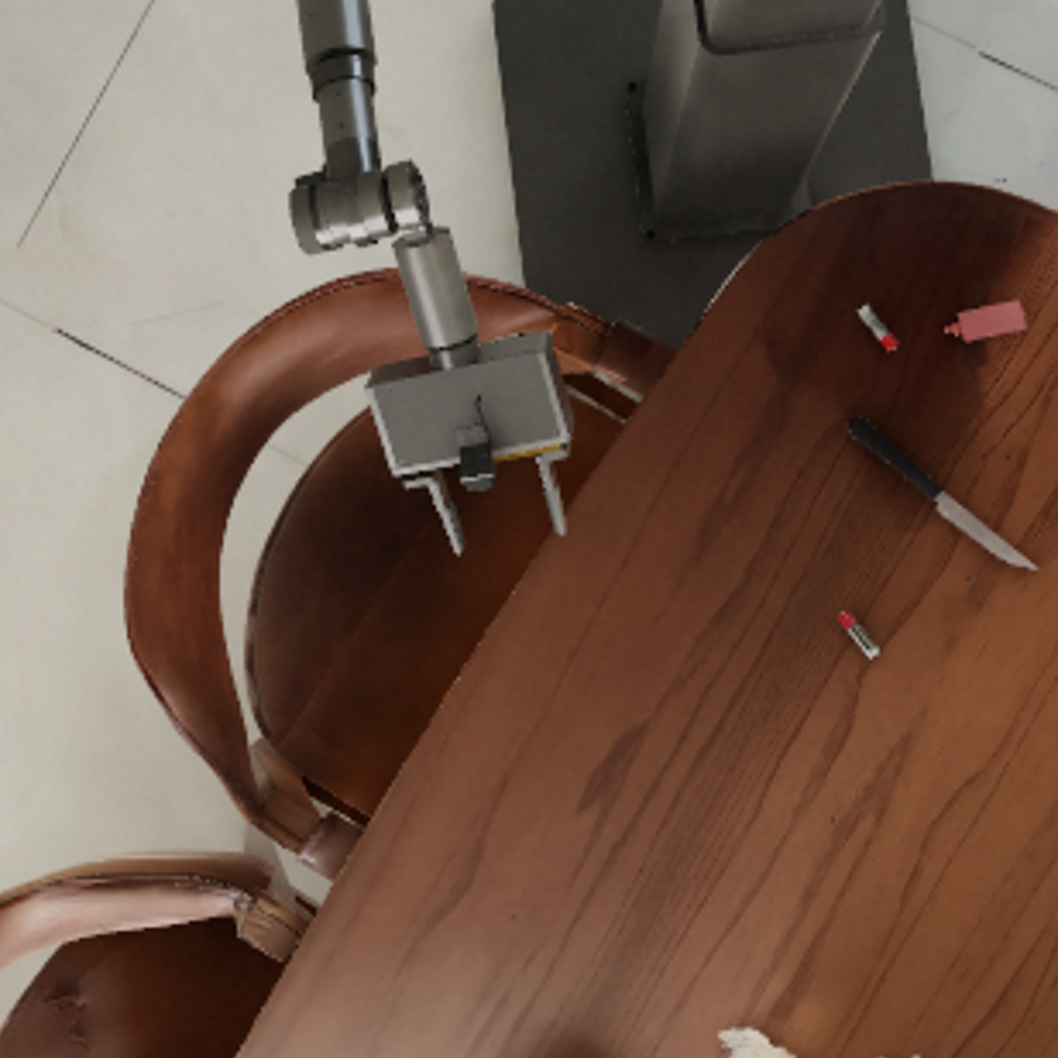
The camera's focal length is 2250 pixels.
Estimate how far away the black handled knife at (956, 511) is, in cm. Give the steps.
Physical size ≈ 18.3 cm
Endpoints: (850, 419), (1019, 566)
Size in the image = √((1019 − 850)² + (566 − 419)²) = 224 px
Distance = focal length × physical size / size in the image = 2250 × 18.3 / 224 = 183.8 cm
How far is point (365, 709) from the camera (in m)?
2.196
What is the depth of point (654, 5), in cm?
269.4
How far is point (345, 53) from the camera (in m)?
1.826
